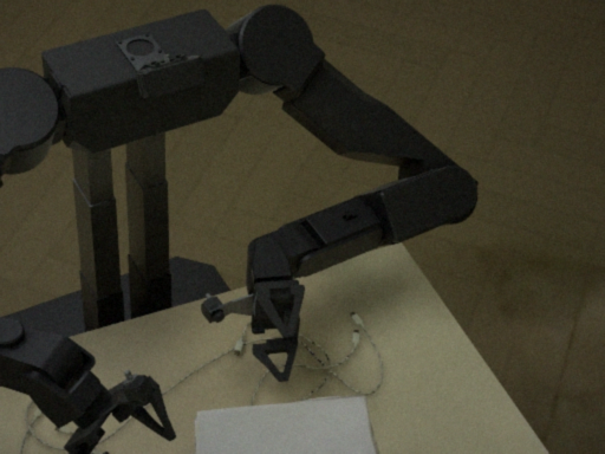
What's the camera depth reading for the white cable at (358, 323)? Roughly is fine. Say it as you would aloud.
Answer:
One hundred ninety-six centimetres
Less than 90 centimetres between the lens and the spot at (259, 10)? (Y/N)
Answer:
N
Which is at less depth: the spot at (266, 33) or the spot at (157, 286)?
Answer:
The spot at (266, 33)
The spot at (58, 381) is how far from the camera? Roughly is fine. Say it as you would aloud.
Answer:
One hundred forty-six centimetres
